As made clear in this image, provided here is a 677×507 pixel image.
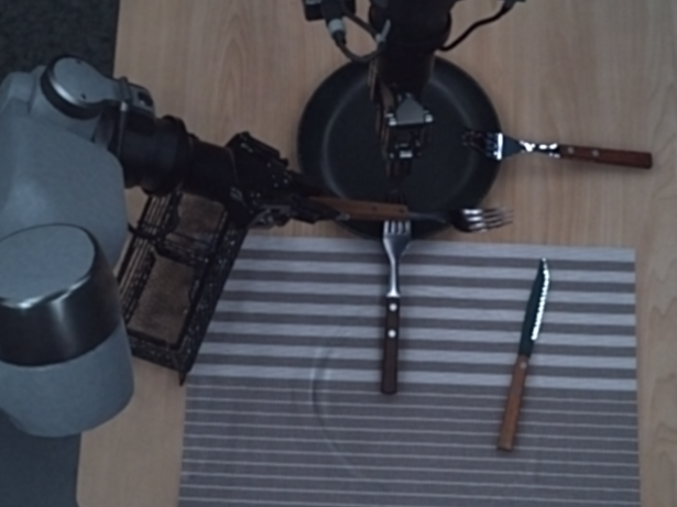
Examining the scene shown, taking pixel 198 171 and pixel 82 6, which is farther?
pixel 82 6

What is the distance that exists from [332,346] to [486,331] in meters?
0.155

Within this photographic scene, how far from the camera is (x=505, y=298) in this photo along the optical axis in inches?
74.47

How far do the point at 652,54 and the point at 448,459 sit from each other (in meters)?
0.489

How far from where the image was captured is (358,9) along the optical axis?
78.76 inches

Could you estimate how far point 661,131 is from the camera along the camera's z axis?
1945 mm

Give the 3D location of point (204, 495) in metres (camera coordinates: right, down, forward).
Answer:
(-0.132, 0.239, 1.836)

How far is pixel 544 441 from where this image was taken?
1843 millimetres

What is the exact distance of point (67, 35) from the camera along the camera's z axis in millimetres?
2660

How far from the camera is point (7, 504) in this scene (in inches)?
86.24

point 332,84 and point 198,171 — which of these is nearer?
point 198,171

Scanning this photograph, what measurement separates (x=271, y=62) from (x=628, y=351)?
0.485 metres

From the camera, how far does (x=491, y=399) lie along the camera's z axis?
1858mm

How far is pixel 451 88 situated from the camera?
195.1cm

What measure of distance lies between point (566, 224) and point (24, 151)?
2.315 feet

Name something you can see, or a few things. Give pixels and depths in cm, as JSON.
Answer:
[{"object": "wooden handled utensil", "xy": [460, 224], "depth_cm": 175.4}, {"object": "fork", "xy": [628, 160], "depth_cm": 191.9}, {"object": "wire cutlery basket", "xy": [157, 249], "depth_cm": 185.6}, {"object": "knife", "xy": [535, 312], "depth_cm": 188.1}]

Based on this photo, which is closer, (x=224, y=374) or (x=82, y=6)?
(x=224, y=374)

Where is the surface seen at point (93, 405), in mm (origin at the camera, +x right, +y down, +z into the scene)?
(-160, 99, 1215)
